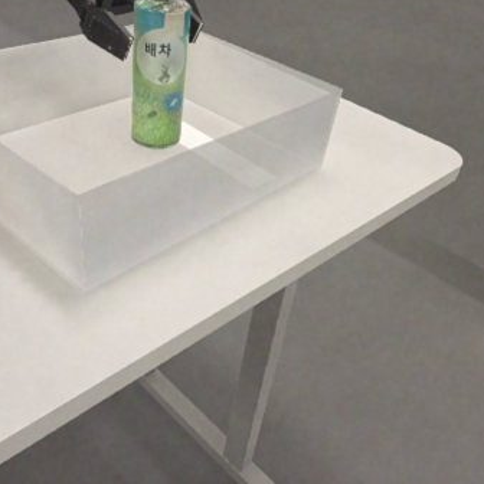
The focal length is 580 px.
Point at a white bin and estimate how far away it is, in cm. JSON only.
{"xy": [260, 114], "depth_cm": 67.8}
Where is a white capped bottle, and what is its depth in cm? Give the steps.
Location: (162, 25)
Opposite edges: (132, 62), (187, 66)
Size in the image = sqrt((187 - 132)^2 + (66 - 62)^2) = 55 px
True size: about 5.5 cm
Distance = focal length * true size / size in the image = 580 * 5.5 / 55 = 58.0 cm
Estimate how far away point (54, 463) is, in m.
1.164
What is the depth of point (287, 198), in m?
0.591
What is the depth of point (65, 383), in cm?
37.6
